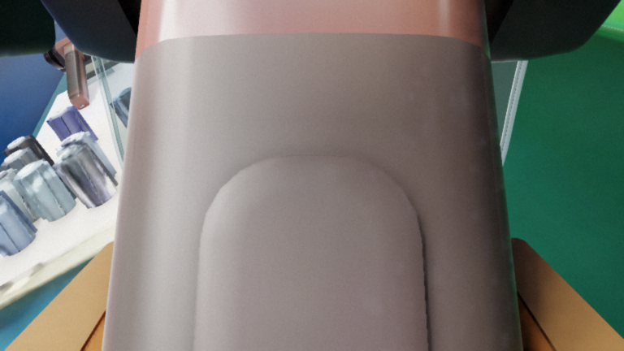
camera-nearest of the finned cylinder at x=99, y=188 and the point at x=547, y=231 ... the point at x=547, y=231
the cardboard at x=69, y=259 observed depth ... 644 mm
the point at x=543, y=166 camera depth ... 449 mm
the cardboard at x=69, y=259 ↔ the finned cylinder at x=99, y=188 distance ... 100 mm
